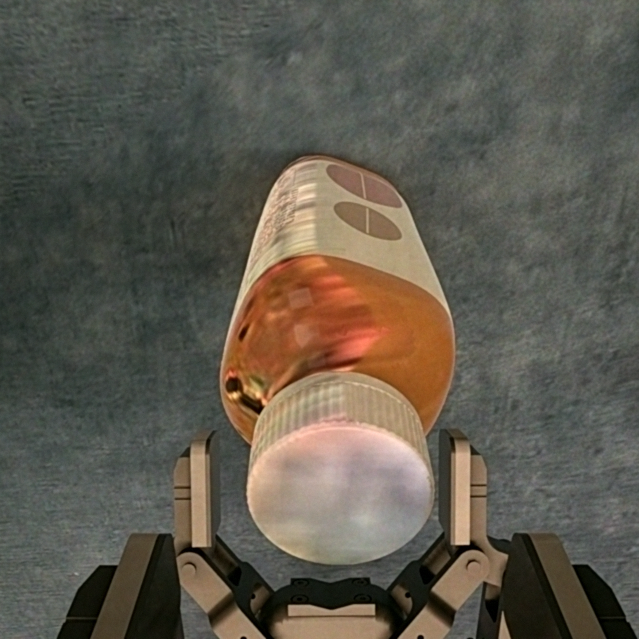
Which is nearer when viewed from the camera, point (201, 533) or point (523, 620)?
point (523, 620)

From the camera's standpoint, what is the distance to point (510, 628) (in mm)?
113

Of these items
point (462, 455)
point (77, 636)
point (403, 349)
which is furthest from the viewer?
point (462, 455)

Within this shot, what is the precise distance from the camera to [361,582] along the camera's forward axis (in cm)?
23.2

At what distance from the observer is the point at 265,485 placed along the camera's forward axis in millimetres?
125

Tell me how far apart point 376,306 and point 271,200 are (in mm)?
98

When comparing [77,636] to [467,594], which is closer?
[77,636]

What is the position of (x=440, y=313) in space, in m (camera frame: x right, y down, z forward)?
(0.032, -0.002, 0.161)

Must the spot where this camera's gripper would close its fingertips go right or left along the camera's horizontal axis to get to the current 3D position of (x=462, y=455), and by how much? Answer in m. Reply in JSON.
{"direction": "right", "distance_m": 0.046}

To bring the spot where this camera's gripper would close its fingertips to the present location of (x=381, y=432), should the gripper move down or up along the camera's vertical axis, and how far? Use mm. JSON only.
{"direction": "up", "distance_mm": 25}

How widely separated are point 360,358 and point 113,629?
76 mm

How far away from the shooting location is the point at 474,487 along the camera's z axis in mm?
216

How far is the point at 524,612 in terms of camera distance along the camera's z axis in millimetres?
105

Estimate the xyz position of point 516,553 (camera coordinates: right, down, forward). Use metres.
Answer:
(0.036, 0.043, 0.110)

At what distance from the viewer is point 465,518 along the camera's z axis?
21.2cm

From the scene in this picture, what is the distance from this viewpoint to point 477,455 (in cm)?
21.5

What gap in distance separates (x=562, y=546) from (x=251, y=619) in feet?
0.46

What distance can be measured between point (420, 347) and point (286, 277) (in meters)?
0.04

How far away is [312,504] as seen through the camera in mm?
127

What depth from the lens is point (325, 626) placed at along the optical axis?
0.703 ft

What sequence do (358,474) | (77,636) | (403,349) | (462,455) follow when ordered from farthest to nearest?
1. (462,455)
2. (403,349)
3. (358,474)
4. (77,636)

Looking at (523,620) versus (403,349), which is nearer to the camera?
(523,620)

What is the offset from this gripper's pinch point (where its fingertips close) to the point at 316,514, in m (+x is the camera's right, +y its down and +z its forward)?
(-0.005, -0.006, 0.014)

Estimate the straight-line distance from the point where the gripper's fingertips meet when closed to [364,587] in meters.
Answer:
0.13

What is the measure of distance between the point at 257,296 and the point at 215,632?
0.13 meters

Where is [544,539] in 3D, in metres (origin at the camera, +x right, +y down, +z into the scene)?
(0.040, 0.039, 0.106)
